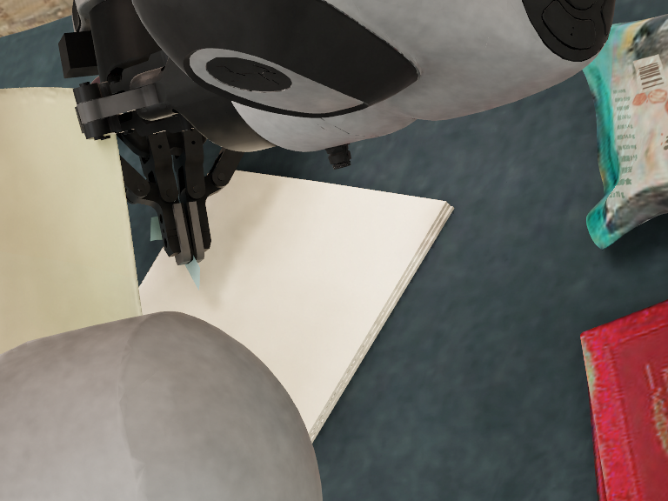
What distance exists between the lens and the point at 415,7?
65.7 cm

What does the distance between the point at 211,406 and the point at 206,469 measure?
0.060ft

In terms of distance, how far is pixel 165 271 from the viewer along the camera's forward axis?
4.031 feet

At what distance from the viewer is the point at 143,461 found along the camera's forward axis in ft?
1.563

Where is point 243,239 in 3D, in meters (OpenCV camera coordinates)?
(-0.060, -0.007, 1.201)

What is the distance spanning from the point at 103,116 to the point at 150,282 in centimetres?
39.8

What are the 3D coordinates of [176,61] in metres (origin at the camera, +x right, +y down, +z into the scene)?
(-0.059, -0.070, 0.678)

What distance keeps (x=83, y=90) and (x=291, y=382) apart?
30.4 cm

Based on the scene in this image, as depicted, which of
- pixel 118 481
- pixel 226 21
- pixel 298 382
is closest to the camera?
pixel 118 481

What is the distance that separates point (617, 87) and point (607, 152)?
0.130 ft

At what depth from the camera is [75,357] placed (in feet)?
1.647

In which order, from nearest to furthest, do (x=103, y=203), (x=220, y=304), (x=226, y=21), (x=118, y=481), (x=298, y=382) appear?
(x=118, y=481) → (x=226, y=21) → (x=103, y=203) → (x=298, y=382) → (x=220, y=304)

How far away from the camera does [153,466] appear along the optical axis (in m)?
0.477

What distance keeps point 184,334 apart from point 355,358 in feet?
1.852

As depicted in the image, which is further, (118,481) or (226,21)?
(226,21)

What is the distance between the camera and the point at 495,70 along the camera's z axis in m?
0.682

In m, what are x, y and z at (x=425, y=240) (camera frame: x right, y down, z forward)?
(0.055, -0.006, 1.098)

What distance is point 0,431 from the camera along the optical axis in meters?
0.493

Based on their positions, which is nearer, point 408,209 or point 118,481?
point 118,481

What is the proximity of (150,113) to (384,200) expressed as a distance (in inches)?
12.78

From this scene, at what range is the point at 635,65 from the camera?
1.020 m

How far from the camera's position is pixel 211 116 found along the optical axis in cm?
81.5

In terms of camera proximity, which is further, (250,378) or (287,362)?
(287,362)
